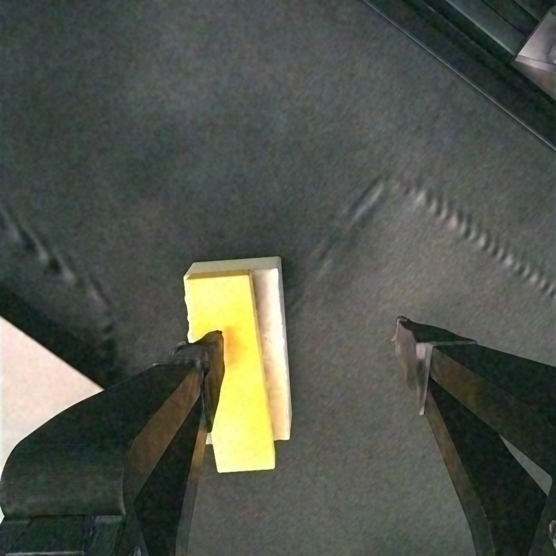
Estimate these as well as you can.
Question: Distance from point x=466, y=84 to point x=106, y=172? (Unit: metres) Number only.
Answer: 0.140

Question: Quick one: depth of point x=106, y=172? (Unit: metres) Number only.
Answer: 0.178

Question: Which is the more faraway one, point x=357, y=336 or point x=519, y=467?
Answer: point x=357, y=336

Question: What's the z-distance of point x=315, y=359 from the camera? (Unit: metres) Number only.
Answer: 0.195

